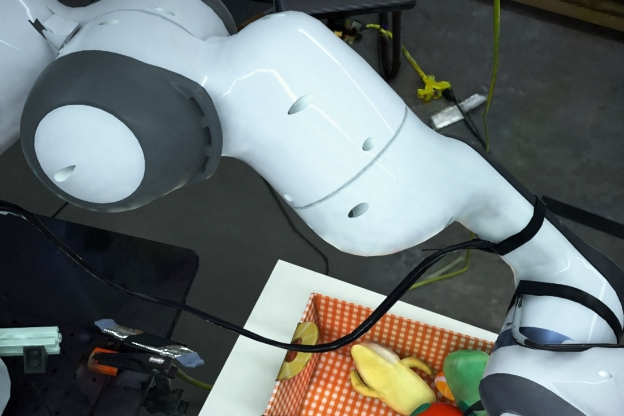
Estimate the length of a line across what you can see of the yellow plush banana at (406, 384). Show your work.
True span ≈ 11.3 cm
Edges: (353, 358), (435, 399)
Span in the image = √((435 − 353)² + (399 − 358)²) = 92 px
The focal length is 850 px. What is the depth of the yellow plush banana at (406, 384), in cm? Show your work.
Depth = focal length × true span / span in the image = 850 × 11.3 / 92 = 104.4 cm
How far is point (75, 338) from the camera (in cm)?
105.3
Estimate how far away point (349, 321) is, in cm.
107.0
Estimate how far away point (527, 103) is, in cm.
250.9
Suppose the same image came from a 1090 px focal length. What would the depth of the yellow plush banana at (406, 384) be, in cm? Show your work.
Depth = focal length × true span / span in the image = 1090 × 11.3 / 92 = 133.9 cm
